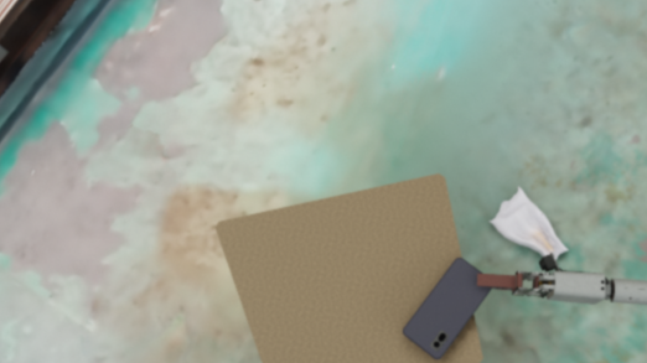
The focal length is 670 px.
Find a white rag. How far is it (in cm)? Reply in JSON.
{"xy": [528, 219], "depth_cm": 171.0}
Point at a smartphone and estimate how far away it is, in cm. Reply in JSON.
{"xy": [440, 321], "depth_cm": 113.0}
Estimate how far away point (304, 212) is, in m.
1.233
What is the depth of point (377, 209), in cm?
122.4
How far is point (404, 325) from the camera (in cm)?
116.3
